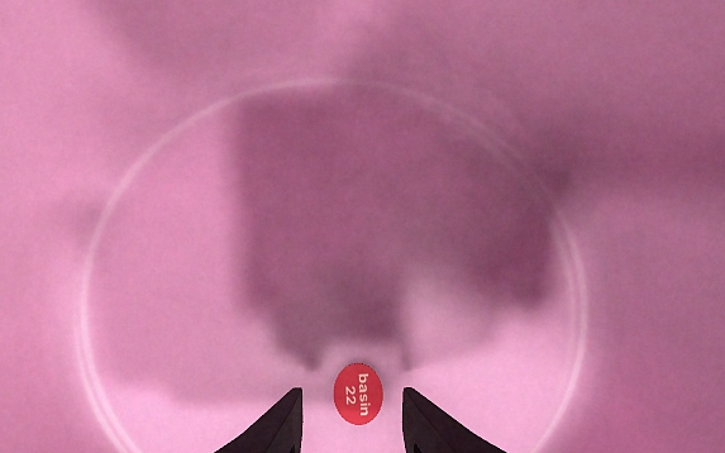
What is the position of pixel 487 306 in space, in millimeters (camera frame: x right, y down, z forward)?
(42, 28, 106)

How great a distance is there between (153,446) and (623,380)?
167 millimetres

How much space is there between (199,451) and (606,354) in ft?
0.49

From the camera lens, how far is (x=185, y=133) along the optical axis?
0.293 feet

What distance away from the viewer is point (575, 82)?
74 millimetres

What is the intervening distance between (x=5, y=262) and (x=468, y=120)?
0.461 feet

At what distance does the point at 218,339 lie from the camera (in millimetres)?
100

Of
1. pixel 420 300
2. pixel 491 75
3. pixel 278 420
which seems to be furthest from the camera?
pixel 420 300

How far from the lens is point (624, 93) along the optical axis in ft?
0.23

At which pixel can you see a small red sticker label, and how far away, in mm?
[363, 396], 105 mm

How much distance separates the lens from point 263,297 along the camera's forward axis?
99 millimetres

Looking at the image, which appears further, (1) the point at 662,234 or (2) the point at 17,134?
(1) the point at 662,234

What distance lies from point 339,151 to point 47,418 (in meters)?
0.13

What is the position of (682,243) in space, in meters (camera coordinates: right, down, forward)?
(0.080, 0.005, 0.081)

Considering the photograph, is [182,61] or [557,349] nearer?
[182,61]

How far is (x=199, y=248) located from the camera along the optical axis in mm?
95

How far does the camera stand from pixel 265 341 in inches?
3.98

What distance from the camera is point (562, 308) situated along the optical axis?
108 millimetres
